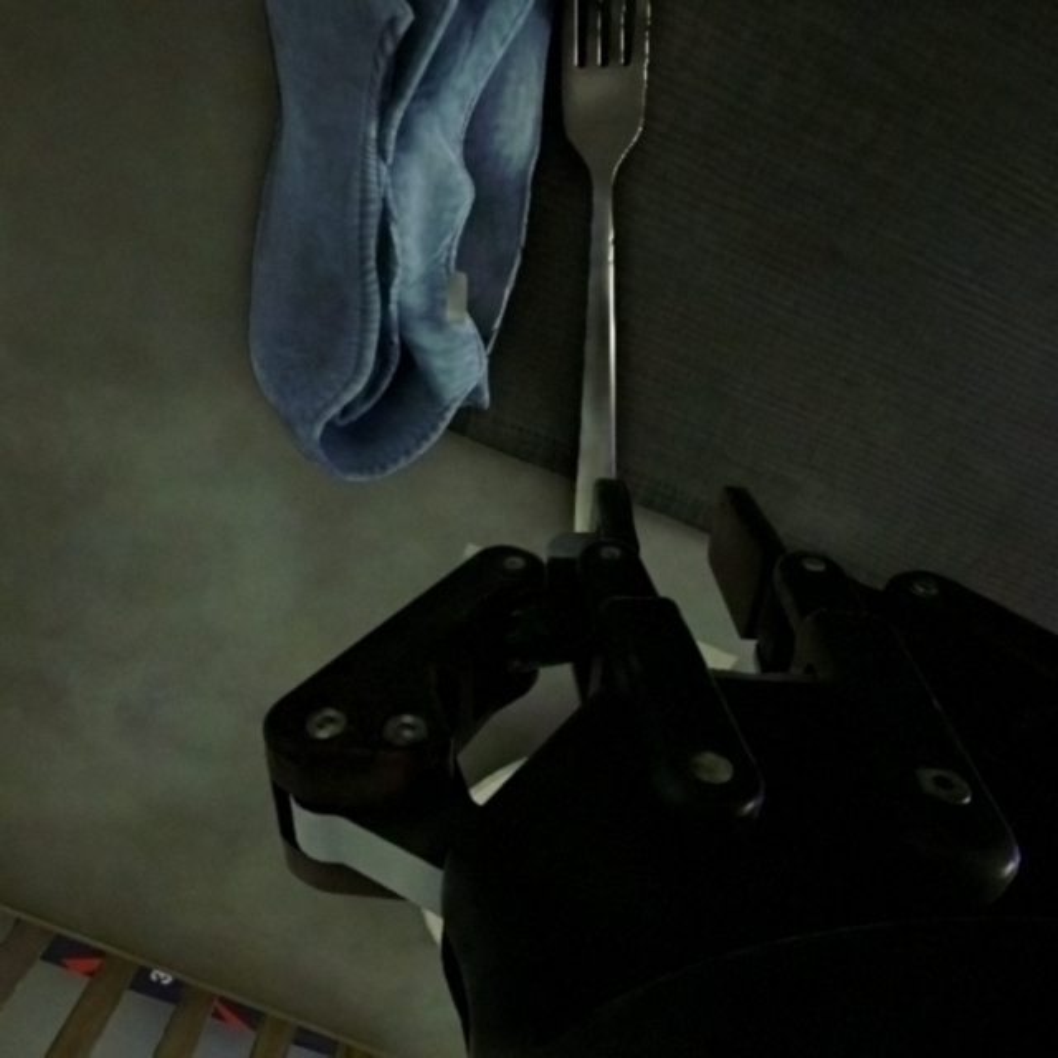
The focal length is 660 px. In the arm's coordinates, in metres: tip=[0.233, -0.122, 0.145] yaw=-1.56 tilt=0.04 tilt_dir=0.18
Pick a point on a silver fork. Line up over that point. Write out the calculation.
Silver fork: pixel (602, 93)
Where the gripper would land: (632, 432)
Gap right in the picture ≈ -0.022 m
Gap up in the picture ≈ 0.103 m
Picture right, in the arm's axes = (cos(yaw), sin(yaw)) = (cos(-1.56), sin(-1.56)) = (0.011, -1.000)
Picture up, in the arm's axes = (-sin(yaw), cos(yaw)) = (1.000, 0.011)
Move = gap right · picture right + gap up · picture up = -0.022 · (0.011, -1.000) + 0.103 · (1.000, 0.011) = (0.103, 0.023) m
New position = tip + move = (0.233, -0.122) + (0.103, 0.023) = (0.336, -0.099) m
Length of the move = √(0.103² + 0.023²) = 0.106 m
Lined up before moving (within 0.02 m)? 0.106 ≥ 0.02, so no
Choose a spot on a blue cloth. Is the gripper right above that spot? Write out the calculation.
Blue cloth: pixel (394, 133)
Where the gripper would land: (632, 432)
Gap right in the picture ≈ -0.071 m
Gap up in the picture ≈ 0.084 m
Picture right, in the arm's axes = (cos(yaw), sin(yaw)) = (cos(-1.56), sin(-1.56)) = (0.011, -1.000)
Picture up, in the arm's axes = (-sin(yaw), cos(yaw)) = (1.000, 0.011)
Move = gap right · picture right + gap up · picture up = -0.071 · (0.011, -1.000) + 0.084 · (1.000, 0.011) = (0.083, 0.072) m
New position = tip + move = (0.233, -0.122) + (0.083, 0.072) = (0.316, -0.050) m
Length of the move = √(0.083² + 0.072²) = 0.110 m
Lined up (within 0.02 m)? 0.110 ≥ 0.02, so no
